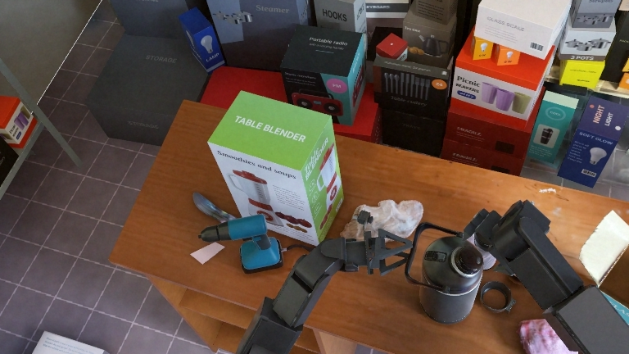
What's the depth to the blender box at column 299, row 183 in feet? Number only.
4.5
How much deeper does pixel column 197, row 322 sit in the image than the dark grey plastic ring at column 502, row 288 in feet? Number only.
2.5
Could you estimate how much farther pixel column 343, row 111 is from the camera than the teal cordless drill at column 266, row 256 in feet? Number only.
3.4
